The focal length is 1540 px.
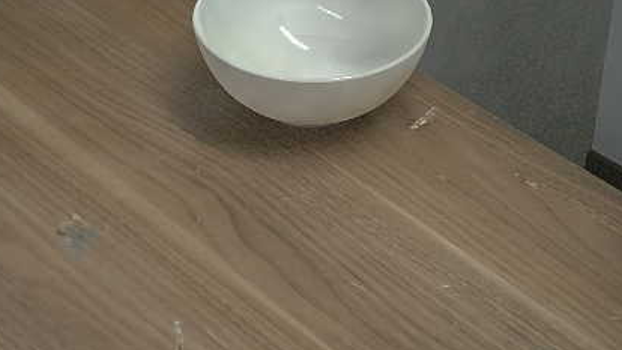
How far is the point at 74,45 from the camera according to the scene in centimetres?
101.4

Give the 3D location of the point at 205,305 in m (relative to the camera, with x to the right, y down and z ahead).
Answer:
(-0.056, 0.069, 0.813)

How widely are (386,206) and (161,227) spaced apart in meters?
0.129

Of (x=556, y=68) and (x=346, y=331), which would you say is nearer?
(x=346, y=331)

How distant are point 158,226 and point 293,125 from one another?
12.4cm

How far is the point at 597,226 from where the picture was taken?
870 mm

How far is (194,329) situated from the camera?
79.8 centimetres

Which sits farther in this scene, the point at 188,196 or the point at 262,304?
the point at 188,196

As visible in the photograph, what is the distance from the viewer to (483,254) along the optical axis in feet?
2.785

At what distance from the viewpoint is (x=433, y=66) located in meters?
1.873

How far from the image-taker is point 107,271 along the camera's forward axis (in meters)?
0.835

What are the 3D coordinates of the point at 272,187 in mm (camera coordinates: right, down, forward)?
(-22, 7, 895)

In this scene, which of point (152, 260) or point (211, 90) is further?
point (211, 90)

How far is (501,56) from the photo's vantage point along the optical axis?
1.960m

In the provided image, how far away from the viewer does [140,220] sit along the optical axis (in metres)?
0.870

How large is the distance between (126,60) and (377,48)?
0.164m

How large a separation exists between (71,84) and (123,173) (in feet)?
0.335
